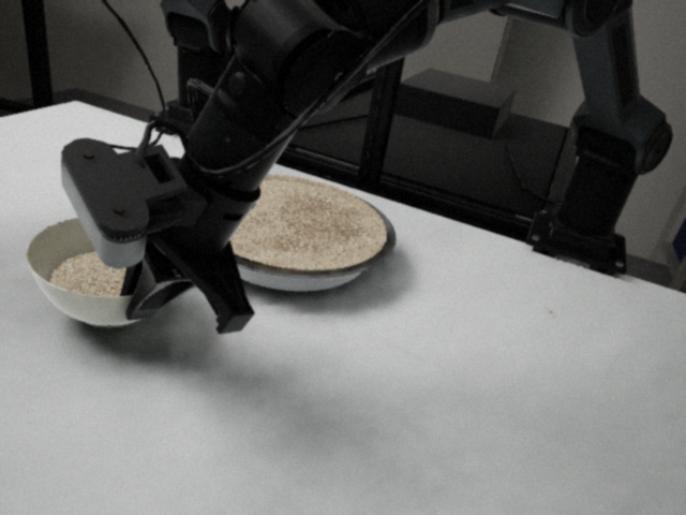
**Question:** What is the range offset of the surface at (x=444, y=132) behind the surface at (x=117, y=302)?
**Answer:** About 78.7 cm.

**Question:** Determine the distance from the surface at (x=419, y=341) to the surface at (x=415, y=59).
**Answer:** About 179.2 cm.

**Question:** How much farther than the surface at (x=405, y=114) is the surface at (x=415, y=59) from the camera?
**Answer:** About 84.2 cm.

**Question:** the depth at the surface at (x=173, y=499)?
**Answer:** About 34.9 cm.

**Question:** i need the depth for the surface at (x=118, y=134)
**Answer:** About 86.1 cm.

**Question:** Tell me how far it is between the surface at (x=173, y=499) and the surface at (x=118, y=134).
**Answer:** About 65.8 cm.

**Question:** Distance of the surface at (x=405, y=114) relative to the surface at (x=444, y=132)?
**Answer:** About 10.9 cm.

